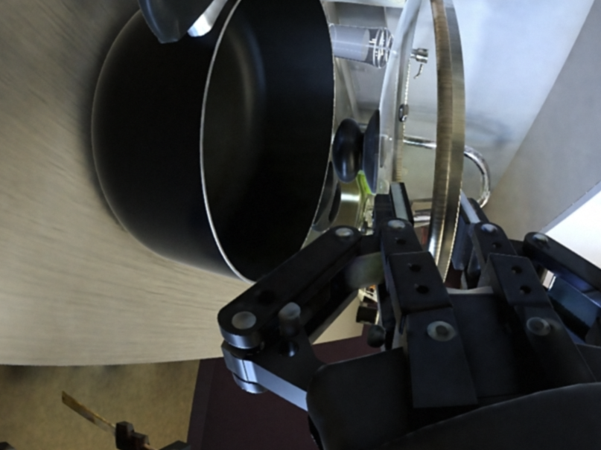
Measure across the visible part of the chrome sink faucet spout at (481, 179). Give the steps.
True size ≈ 13.7 cm
Edge pixels: (473, 148), (487, 202)
Size in pixels = √((487 - 473)² + (202 - 148)²) = 56 px
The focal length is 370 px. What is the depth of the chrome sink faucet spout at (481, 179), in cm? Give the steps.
Distance = focal length · true size / size in pixels = 370 · 13.7 / 56 = 90.5 cm
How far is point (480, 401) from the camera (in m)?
0.068
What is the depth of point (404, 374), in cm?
7.5
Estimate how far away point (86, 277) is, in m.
0.211
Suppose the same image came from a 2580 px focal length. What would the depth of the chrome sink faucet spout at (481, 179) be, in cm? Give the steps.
Distance = focal length · true size / size in pixels = 2580 · 13.7 / 56 = 631.2 cm
